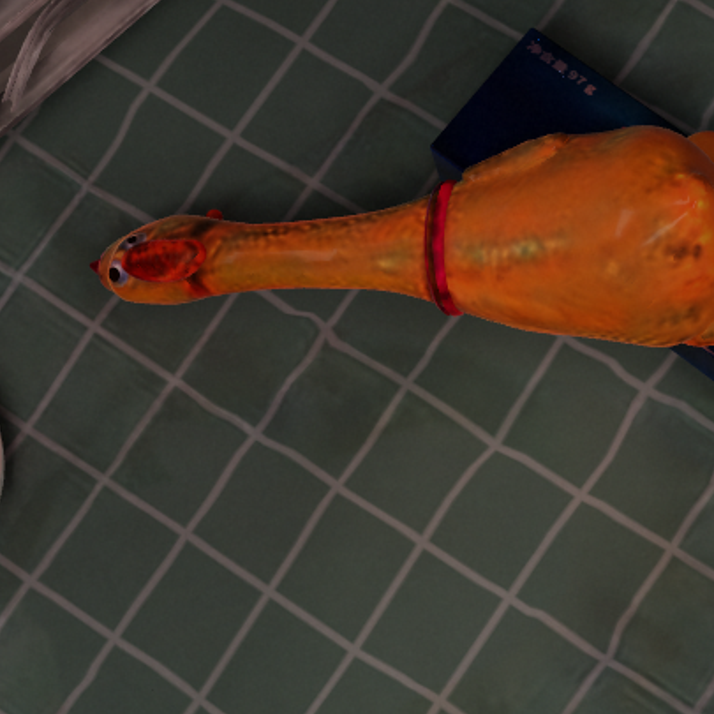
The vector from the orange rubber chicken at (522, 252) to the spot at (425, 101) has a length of 131 mm.
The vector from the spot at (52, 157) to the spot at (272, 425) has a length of 147 mm.
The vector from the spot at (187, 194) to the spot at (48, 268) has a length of 63 mm.
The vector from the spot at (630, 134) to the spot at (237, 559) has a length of 217 mm.
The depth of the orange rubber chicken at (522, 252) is 784 mm.
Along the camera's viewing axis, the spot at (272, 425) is 864 mm out.
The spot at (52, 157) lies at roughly 909 mm from the camera.
